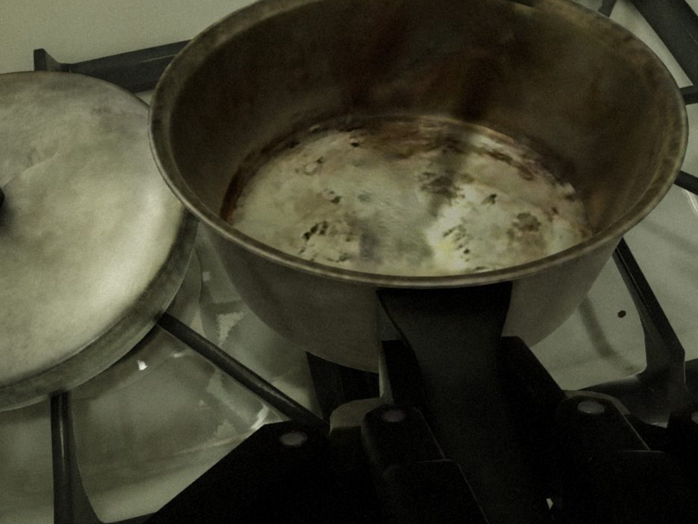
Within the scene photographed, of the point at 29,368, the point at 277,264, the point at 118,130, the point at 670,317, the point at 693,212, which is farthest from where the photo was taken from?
the point at 693,212

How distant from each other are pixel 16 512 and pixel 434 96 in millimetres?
246

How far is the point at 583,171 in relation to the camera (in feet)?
0.855

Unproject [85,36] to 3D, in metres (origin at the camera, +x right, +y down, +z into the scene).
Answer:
(-0.150, -0.128, 0.395)

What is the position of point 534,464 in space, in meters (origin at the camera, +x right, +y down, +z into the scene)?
(0.037, 0.040, 0.137)

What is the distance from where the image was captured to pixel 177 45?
0.377 m

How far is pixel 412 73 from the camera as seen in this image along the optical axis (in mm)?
292

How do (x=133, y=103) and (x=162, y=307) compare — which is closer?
(x=162, y=307)

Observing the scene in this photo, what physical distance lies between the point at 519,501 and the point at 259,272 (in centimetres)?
9.2

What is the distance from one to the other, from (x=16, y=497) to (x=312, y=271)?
205 millimetres

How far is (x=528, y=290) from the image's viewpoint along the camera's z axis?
178 millimetres

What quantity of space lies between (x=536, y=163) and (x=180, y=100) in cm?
14.1

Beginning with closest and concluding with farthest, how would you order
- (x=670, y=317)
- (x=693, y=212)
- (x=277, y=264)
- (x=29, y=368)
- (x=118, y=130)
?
(x=277, y=264) → (x=29, y=368) → (x=118, y=130) → (x=670, y=317) → (x=693, y=212)

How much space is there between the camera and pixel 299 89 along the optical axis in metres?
0.281

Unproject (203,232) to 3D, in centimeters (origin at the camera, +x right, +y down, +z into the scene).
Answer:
(-7.4, -1.5, 35.1)

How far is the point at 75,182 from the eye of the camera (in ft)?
0.889

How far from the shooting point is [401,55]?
0.943 feet

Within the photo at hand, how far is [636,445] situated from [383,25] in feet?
0.696

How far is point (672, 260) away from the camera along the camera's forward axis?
1.104 feet

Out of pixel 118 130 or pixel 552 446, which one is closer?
pixel 552 446

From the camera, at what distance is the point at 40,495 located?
0.947ft

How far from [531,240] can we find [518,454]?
124 millimetres

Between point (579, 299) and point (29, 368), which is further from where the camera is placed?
point (29, 368)
